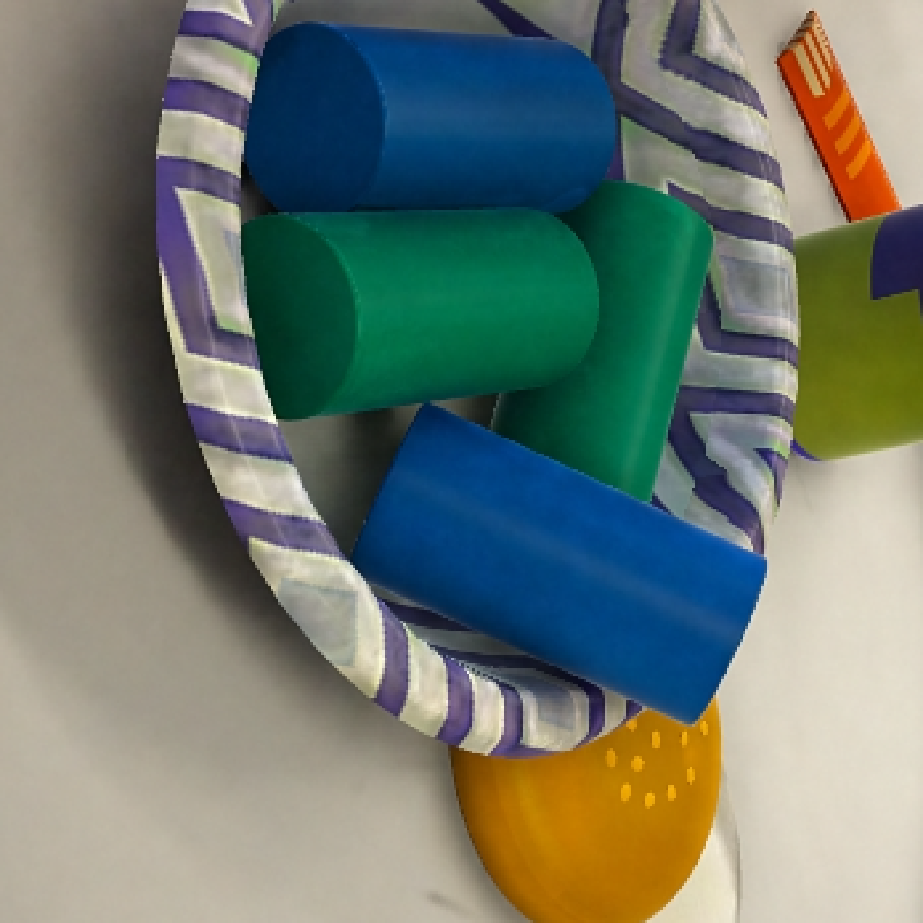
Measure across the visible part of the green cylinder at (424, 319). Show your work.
Actual span ≈ 2.9 cm
Endpoints: (411, 210), (435, 400)
Span in the image = √((435 - 411)² + (400 - 210)²) = 192 px
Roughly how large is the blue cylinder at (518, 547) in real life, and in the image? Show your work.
Actual span ≈ 5.9 cm
Endpoints: (381, 484), (737, 648)
Span in the image = √((737 - 381)² + (648 - 484)²) = 392 px
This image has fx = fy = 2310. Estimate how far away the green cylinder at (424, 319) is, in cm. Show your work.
Distance = focal length × actual span / span in the image = 2310 × 2.9 / 192 = 34.9 cm
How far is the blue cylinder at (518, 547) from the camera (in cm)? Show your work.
Distance = focal length × actual span / span in the image = 2310 × 5.9 / 392 = 34.8 cm
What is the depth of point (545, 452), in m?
0.38
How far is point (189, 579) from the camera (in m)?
0.34
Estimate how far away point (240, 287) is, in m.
0.31
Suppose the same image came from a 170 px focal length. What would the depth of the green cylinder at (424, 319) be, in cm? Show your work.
Distance = focal length × actual span / span in the image = 170 × 2.9 / 192 = 2.6 cm
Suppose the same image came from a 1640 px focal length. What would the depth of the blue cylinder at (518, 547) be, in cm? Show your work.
Distance = focal length × actual span / span in the image = 1640 × 5.9 / 392 = 24.7 cm
